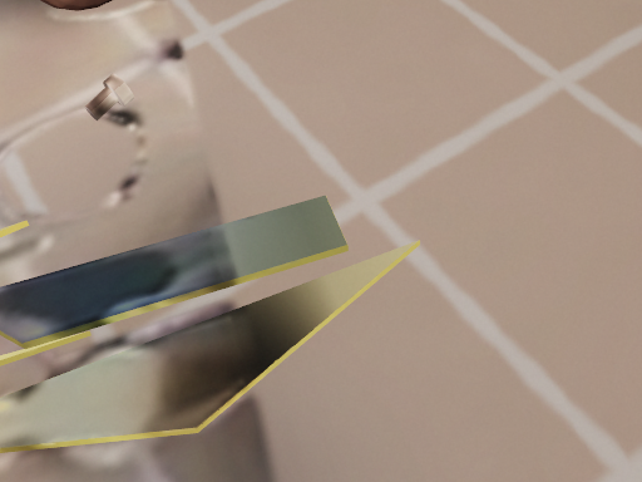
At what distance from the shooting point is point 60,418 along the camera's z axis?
0.096 meters

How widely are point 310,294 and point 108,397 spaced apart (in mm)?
28

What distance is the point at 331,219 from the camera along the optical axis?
113 millimetres

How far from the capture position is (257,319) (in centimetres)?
10.4

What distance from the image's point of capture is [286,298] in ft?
0.347

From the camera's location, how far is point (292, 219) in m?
0.113

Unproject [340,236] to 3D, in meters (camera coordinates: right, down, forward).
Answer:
(0.002, -0.001, 0.110)

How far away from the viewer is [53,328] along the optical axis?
0.101 m

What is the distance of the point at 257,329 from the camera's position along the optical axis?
0.103 m

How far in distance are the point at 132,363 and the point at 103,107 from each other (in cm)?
4.9

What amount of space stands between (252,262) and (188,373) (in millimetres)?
17

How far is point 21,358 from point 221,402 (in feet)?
0.090

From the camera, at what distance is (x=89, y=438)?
3.70 inches

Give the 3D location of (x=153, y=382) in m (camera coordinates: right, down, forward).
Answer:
(-0.020, 0.017, 0.098)

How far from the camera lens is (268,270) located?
0.107 m

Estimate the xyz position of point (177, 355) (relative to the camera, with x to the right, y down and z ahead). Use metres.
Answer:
(-0.018, 0.014, 0.101)
